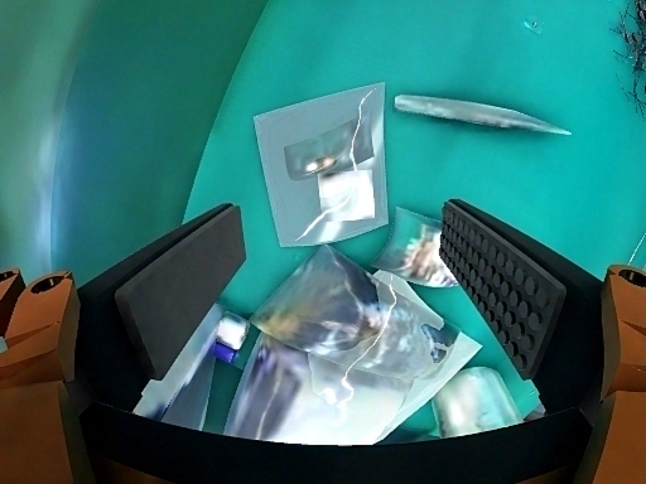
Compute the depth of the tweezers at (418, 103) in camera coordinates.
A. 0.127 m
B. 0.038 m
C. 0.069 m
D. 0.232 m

A

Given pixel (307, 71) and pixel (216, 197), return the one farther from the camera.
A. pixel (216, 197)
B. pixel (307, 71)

A

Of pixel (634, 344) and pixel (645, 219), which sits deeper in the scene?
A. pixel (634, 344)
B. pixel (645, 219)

B

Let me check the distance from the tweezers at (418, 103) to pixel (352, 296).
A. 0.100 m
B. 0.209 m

A

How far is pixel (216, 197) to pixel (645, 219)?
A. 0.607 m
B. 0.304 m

B

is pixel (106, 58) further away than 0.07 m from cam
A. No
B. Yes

B

